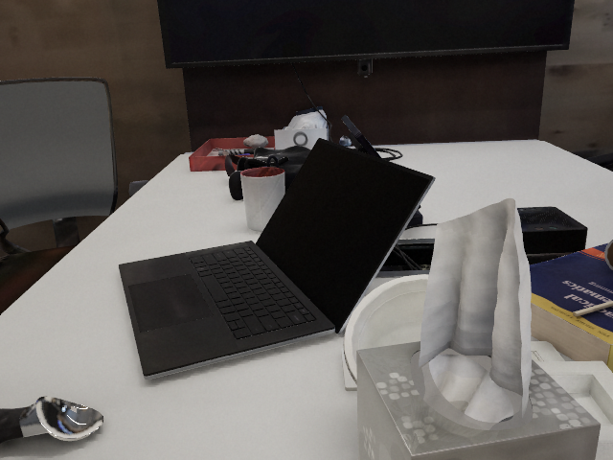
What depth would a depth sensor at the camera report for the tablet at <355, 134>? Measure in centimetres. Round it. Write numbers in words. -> Ninety-four centimetres
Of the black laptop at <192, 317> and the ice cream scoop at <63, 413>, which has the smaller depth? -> The ice cream scoop
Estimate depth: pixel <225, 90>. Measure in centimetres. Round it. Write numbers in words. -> One hundred eighty centimetres
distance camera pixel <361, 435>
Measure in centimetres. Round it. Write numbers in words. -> Forty centimetres
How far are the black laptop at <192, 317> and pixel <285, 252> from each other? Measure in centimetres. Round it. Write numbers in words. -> Twenty-one centimetres
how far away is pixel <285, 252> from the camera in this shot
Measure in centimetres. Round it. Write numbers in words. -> Eighty-six centimetres
